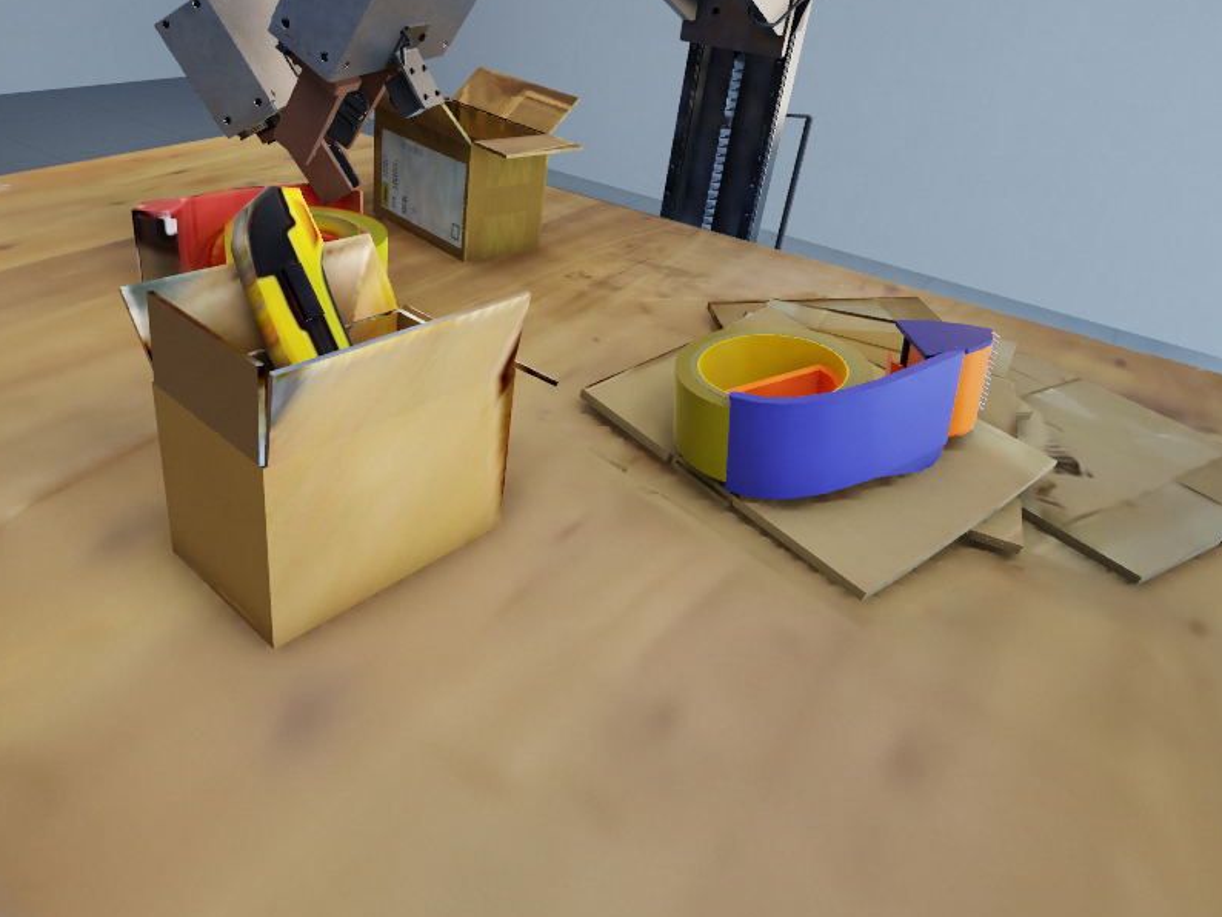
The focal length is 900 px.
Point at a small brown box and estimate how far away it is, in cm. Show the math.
Position in the image: (402, 491)
Edge pixels: (163, 475), (512, 399)
Size in the image = √((512 − 163)² + (475 − 399)²) = 357 px
Real size ≈ 15.1 cm
Distance from the camera = focal length × real size / size in the image = 900 × 15.1 / 357 = 38.1 cm
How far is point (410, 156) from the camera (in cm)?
76.7
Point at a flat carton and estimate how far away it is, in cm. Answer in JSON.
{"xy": [1007, 517], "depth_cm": 46.6}
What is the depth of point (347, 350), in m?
0.31
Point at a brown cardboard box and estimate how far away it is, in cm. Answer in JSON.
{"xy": [454, 186], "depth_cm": 72.9}
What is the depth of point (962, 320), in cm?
73.9
